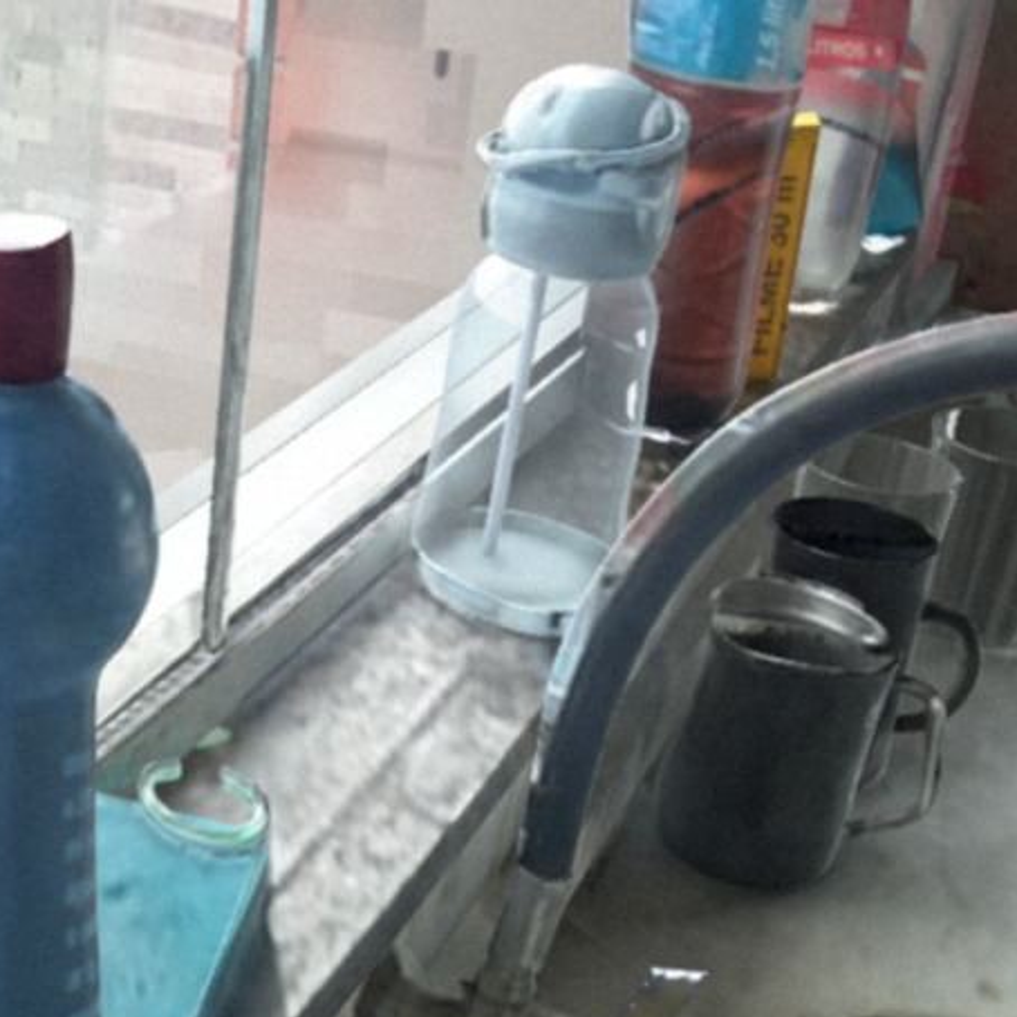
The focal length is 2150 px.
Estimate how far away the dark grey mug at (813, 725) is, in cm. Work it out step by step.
Real size ≈ 14.1 cm
Edges: (767, 891), (848, 604)
Size in pixels = √((848 − 767)² + (891 − 604)²) = 298 px
Depth = focal length × real size / size in pixels = 2150 × 14.1 / 298 = 101.7 cm
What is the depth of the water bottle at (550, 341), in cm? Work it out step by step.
Real size ≈ 21.4 cm
Edges: (502, 626), (597, 65)
Size in pixels = √((597 − 502)² + (626 − 65)²) = 569 px
Depth = focal length × real size / size in pixels = 2150 × 21.4 / 569 = 80.9 cm
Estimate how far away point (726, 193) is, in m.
1.02
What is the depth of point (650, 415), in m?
1.07
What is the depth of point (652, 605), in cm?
65.6
